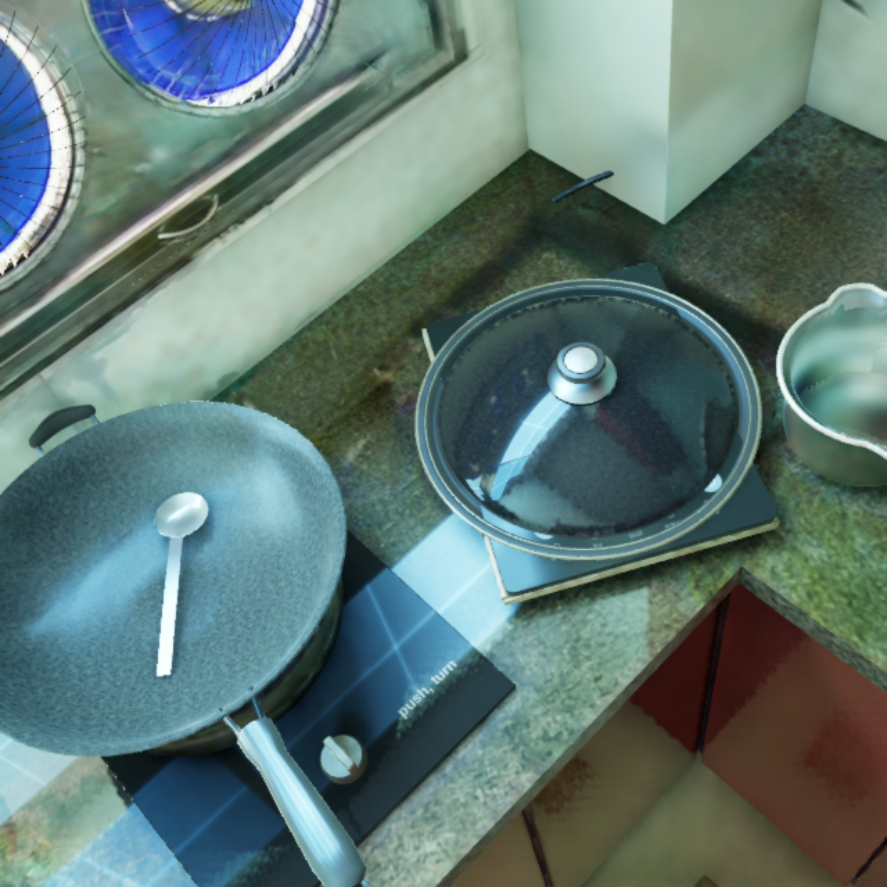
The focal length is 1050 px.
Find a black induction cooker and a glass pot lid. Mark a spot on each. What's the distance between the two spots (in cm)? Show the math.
Black induction cooker: pixel (517, 573), depth ≈ 101.7 cm
Glass pot lid: pixel (617, 456), depth ≈ 103.0 cm
Difference across the image ≈ 15.0 cm
Depth difference = 103.0 - 101.7 = 1.3 cm
Distance = sqrt(difference across the image^2 + depth difference^2) = sqrt(15.0^2 + 1.3^2) = 15.1 cm
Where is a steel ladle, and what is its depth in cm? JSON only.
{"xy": [176, 516], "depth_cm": 105.7}
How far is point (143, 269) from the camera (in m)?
1.058
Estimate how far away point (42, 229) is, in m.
0.987
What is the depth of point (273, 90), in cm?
107.9
